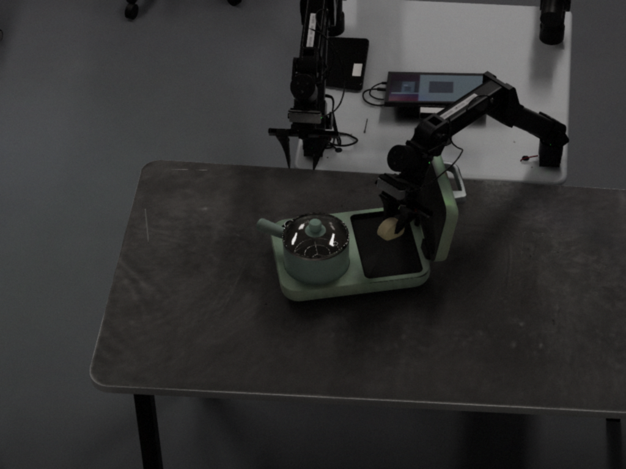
distance between the small green pot located at 335,266 and the surface at 361,345 (feet) = 0.6
camera-to-small green pot located at 335,266 distance (feet) = 14.2
the surface at 604,228 distance from the smooth cream white bun located at 388,228 (feet) = 2.0
the smooth cream white bun located at 388,228 camera depth (feet) = 14.1
spatial distance the surface at 368,138 to the glass pot lid located at 330,231 (feet) = 1.8
